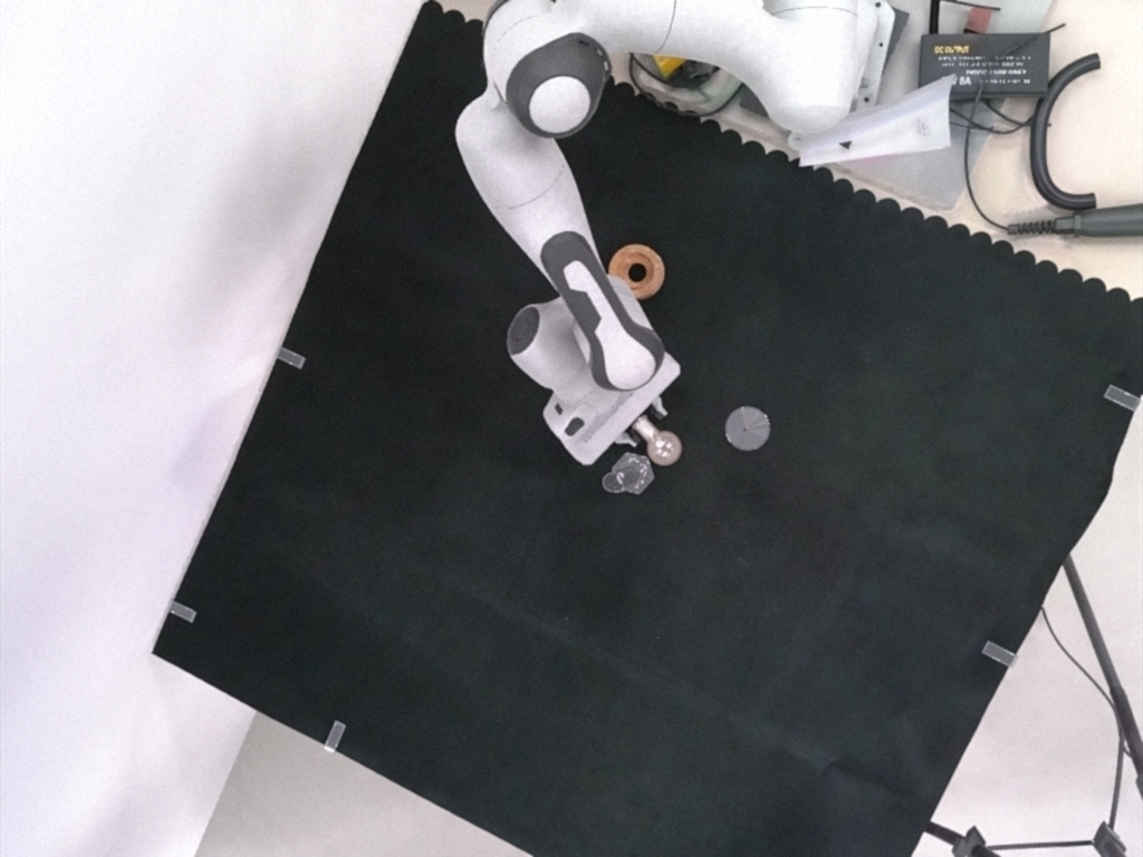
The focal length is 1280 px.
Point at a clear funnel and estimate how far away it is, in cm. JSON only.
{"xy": [751, 437], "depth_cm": 186.4}
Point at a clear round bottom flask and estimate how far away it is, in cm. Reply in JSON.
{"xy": [660, 450], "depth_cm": 186.7}
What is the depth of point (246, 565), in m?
2.046
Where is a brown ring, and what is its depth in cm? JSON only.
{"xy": [653, 280], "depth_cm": 188.2}
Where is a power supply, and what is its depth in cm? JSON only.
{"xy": [970, 65], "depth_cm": 177.5}
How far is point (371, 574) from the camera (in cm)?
200.7
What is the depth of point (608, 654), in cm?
193.9
